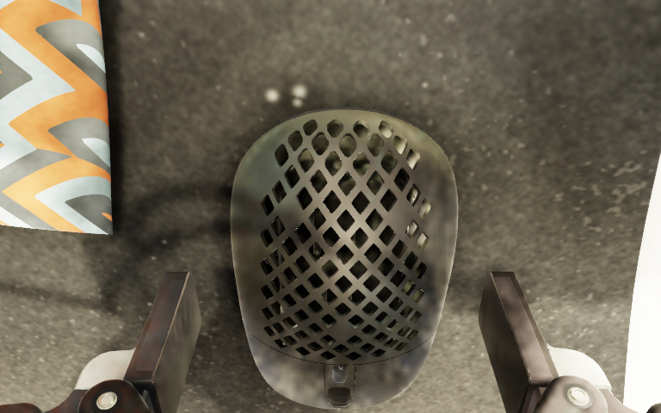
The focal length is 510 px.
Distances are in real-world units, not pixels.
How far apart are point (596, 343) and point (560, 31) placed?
13.0cm

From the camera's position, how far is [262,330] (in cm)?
15.1

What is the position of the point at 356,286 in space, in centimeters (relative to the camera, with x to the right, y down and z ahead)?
(0.7, 2.1, 13.3)

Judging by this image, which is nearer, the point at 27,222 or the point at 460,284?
the point at 27,222

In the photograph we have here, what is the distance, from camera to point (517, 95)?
13.4 centimetres

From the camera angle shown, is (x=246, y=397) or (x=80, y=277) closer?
(x=80, y=277)

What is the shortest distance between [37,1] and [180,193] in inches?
2.50

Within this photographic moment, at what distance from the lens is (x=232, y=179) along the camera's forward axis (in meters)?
0.15

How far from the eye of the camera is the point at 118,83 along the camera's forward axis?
13.8 centimetres

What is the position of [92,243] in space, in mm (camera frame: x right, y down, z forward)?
(-79, 12, 169)

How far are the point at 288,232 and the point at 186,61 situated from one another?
0.175 ft

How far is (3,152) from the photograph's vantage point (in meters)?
0.14

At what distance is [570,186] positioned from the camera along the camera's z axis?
0.15 metres

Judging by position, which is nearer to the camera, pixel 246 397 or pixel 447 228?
pixel 447 228

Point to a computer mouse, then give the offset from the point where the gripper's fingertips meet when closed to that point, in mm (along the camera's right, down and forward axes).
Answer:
(324, 334), offset (-4, 17, -22)

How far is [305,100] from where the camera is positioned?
14.1 cm

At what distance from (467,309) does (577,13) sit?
0.353ft

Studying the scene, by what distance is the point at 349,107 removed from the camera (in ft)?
0.45
